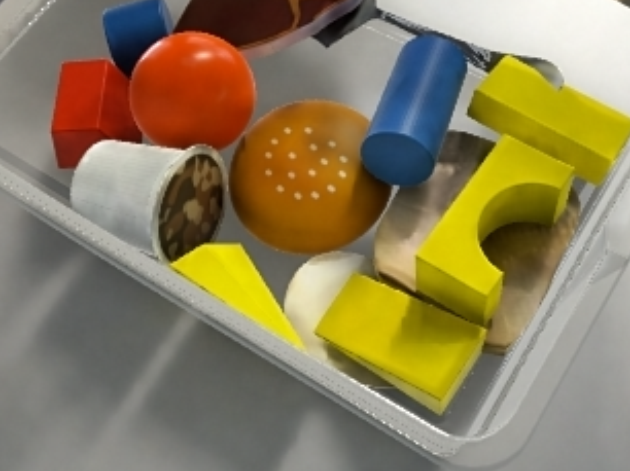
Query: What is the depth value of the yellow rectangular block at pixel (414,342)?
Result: 30.4 cm
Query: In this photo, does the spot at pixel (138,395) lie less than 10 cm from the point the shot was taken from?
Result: no
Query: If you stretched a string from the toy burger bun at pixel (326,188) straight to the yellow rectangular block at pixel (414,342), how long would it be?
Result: 7.2 cm
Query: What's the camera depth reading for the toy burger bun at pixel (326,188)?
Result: 33.8 cm
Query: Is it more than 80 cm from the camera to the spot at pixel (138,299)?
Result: no
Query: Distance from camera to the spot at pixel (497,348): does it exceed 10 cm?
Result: yes
